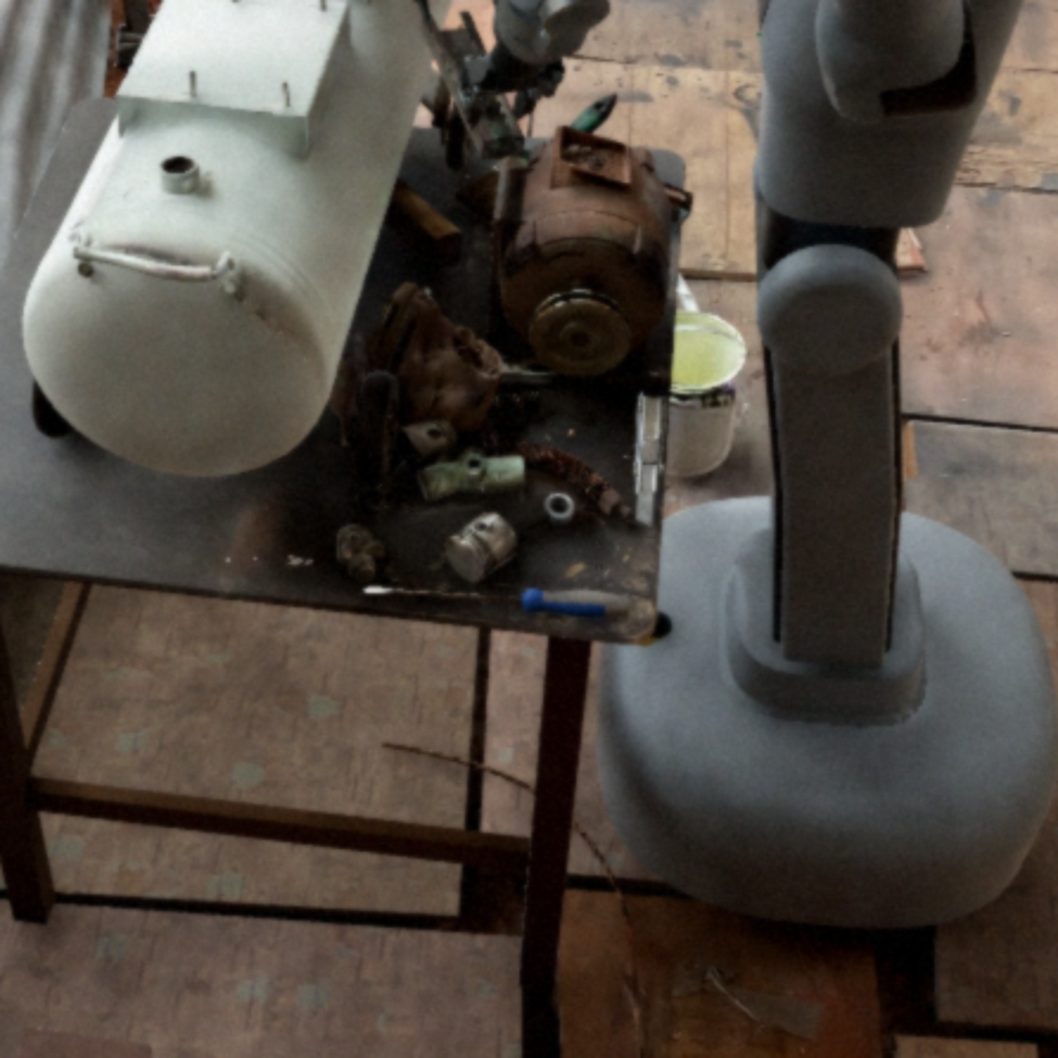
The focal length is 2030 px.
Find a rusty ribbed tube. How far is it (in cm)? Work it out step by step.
Location: (613, 506)
Opposite edges: (465, 429), (625, 501)
Span in the image = √((625 − 465)² + (501 − 429)²) = 175 px
Real span ≈ 18.5 cm
Distance = focal length × real span / span in the image = 2030 × 18.5 / 175 = 214.6 cm
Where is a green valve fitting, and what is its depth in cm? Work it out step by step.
Location: (511, 473)
Opposite edges: (417, 477), (523, 465)
Span in the image = √((523 − 417)² + (477 − 465)²) = 107 px
Real span ≈ 10.8 cm
Distance = focal length × real span / span in the image = 2030 × 10.8 / 107 = 204.9 cm
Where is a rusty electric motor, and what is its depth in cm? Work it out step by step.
Location: (565, 257)
Opposite edges: (575, 374), (587, 133)
Span in the image = √((587 − 575)² + (374 − 133)²) = 241 px
Real span ≈ 26.5 cm
Distance = focal length × real span / span in the image = 2030 × 26.5 / 241 = 223.2 cm
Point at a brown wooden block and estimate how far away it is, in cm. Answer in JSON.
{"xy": [440, 252], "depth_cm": 229.5}
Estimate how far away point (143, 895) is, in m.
2.543
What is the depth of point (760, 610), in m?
2.453
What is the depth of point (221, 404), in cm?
183.5
